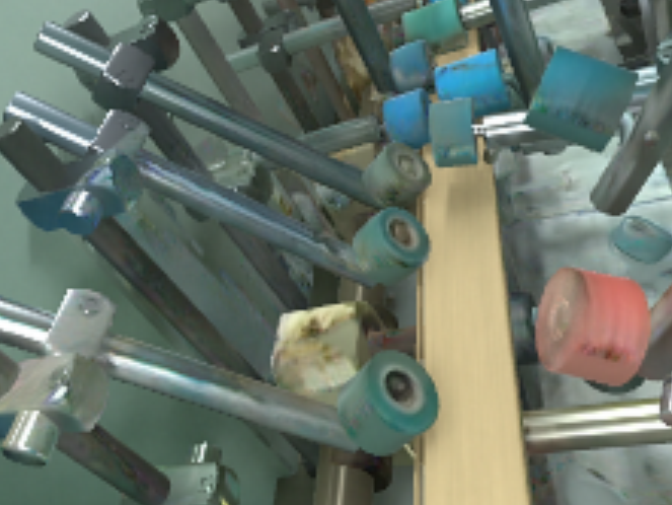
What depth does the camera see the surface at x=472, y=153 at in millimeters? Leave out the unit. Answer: 460
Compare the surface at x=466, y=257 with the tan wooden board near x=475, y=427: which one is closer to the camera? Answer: tan wooden board near x=475, y=427
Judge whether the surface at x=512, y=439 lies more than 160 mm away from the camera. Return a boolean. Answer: true
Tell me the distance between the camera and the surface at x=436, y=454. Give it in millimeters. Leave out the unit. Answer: 384
